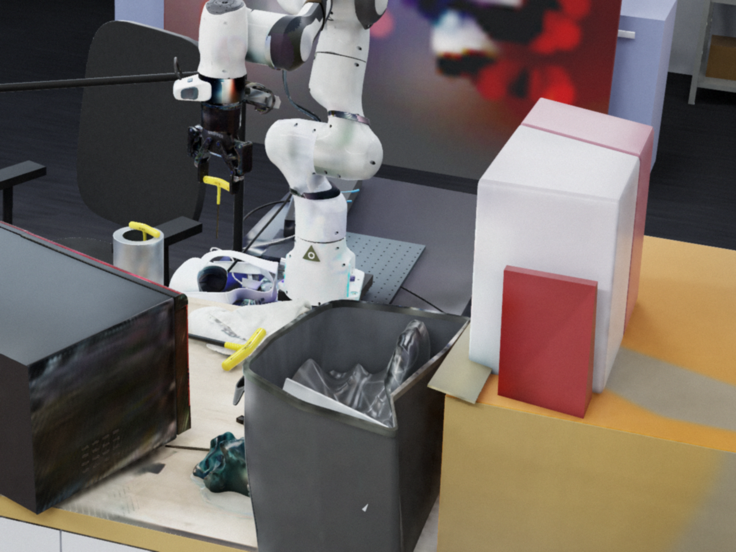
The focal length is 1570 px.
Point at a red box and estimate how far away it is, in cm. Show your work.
Location: (552, 310)
Opposite edges: (500, 339), (594, 344)
Span in pixels = √((594 − 500)² + (344 − 339)²) = 94 px
Actual span ≈ 13.2 cm
Distance from the camera = focal length × actual span ÷ span in pixels = 1570 × 13.2 ÷ 94 = 220.5 cm
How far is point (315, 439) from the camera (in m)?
2.238
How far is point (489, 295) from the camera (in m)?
2.240
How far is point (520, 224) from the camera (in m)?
2.184
